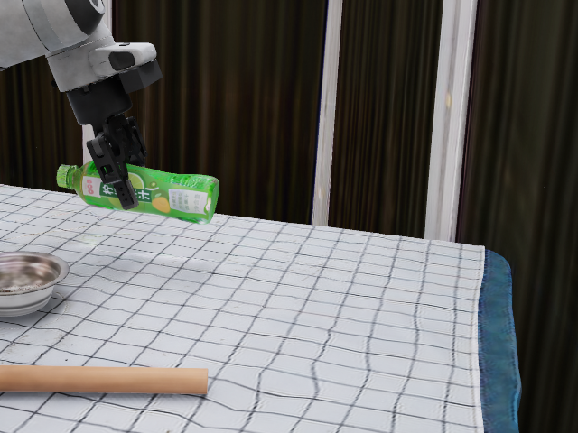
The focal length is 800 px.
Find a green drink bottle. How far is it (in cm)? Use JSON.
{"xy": [198, 193], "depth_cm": 103.8}
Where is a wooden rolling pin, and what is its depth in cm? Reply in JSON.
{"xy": [97, 380], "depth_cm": 78.5}
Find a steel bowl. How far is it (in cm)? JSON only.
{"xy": [48, 265], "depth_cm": 100.7}
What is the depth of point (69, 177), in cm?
106.3
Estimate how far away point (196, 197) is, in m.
1.04
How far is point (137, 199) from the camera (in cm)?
104.5
